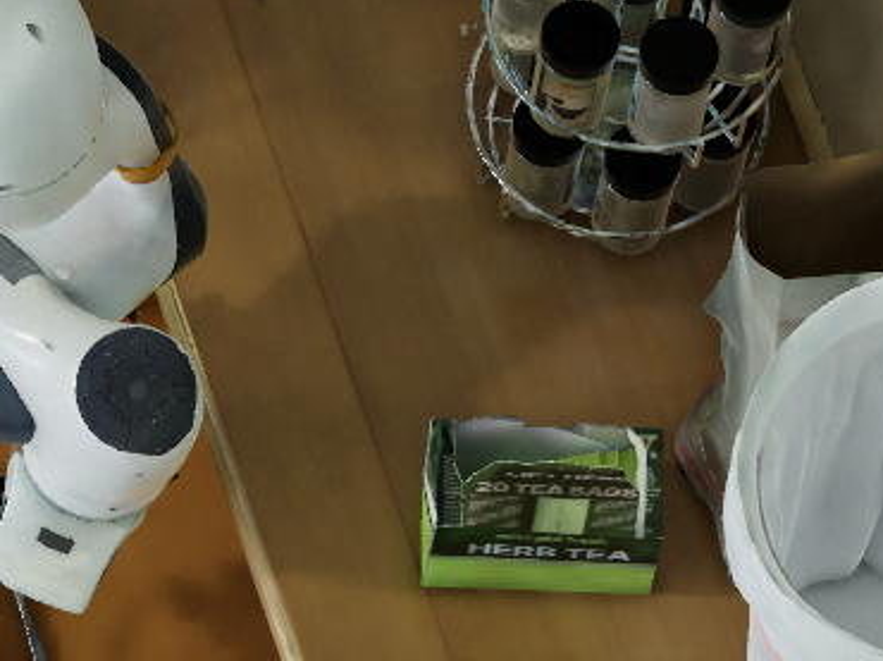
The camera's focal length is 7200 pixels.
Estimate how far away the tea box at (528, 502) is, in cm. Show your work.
Actual size ~ 13.6 cm
Opposite edges: (422, 499), (663, 508)
Size in pixels = sqrt((663 - 422)**2 + (508 - 499)**2) = 241 px
Depth = focal length * actual size / size in pixels = 7200 * 13.6 / 241 = 406.3 cm
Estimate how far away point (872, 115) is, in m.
4.133
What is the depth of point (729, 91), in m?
4.155
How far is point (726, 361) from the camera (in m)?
4.086
